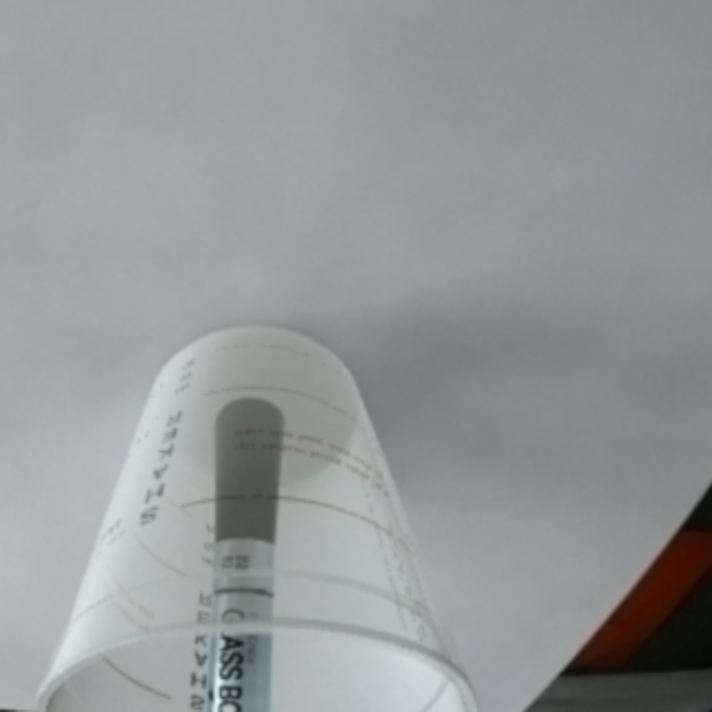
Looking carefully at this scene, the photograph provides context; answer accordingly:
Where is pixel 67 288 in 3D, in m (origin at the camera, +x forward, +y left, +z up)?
(0.175, 0.082, 0.022)

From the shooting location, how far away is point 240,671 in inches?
5.43

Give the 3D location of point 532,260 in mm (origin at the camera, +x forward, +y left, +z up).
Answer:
(191, -53, 30)

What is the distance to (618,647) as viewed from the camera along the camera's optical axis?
5.650 feet

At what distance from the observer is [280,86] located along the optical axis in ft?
0.509

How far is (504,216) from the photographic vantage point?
7.17 inches

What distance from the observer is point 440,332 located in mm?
201

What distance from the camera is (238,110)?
0.515ft

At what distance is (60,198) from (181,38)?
0.054 m

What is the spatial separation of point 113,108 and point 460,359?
0.126 metres

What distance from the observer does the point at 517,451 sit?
232 millimetres

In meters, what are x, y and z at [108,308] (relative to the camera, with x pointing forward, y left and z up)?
(0.181, 0.071, 0.015)

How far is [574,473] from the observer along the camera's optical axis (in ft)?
0.793

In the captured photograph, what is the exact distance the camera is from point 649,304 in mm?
203

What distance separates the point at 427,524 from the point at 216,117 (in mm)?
167

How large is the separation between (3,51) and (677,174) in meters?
0.188
